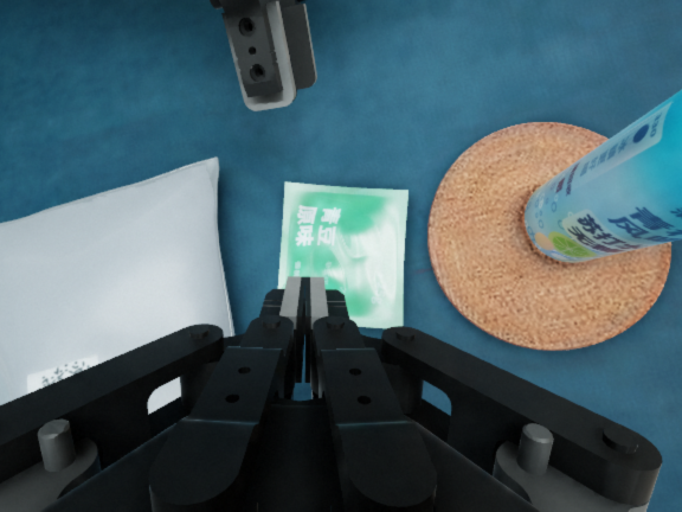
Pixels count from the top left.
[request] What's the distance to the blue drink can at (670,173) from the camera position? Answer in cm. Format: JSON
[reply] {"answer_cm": 15.8}
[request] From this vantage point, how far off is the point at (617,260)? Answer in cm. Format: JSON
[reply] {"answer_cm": 28.4}
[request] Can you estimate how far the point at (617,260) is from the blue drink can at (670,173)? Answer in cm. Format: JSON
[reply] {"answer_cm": 14.4}
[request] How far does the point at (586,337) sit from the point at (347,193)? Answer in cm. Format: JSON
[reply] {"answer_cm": 18.2}
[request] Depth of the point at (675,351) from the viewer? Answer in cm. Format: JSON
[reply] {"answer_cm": 28.2}
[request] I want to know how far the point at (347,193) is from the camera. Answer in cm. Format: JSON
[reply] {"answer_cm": 29.5}
